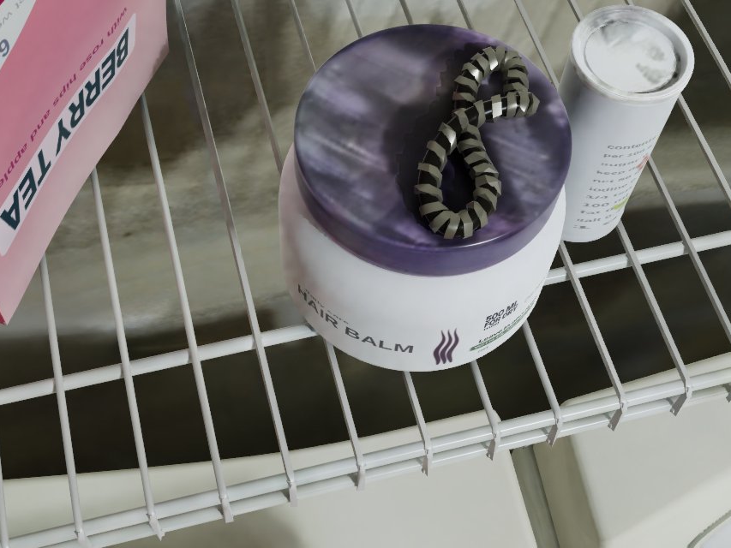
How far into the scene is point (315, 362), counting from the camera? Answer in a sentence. I'd say 1.108 m.
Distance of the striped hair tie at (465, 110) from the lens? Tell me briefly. 0.329 m, roughly.
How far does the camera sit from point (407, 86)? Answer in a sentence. The camera is 0.344 m from point (407, 86).
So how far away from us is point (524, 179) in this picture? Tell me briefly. 0.329 m from the camera.
